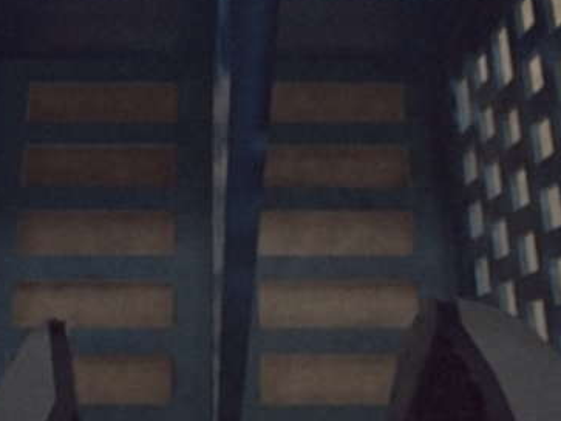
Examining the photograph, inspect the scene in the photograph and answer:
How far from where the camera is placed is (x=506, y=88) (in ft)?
0.781

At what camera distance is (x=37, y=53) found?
287 millimetres

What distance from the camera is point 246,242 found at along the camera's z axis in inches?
3.79

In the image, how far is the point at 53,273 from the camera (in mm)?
272

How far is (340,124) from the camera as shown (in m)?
0.296

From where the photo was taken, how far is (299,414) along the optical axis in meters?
0.268

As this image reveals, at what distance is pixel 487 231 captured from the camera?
0.838 ft

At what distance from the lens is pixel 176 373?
267 millimetres

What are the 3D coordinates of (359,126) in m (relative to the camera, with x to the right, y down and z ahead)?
(0.028, -0.030, 0.297)

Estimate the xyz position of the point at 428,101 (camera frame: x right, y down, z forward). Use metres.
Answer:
(0.053, -0.040, 0.302)

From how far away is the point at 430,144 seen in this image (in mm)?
297
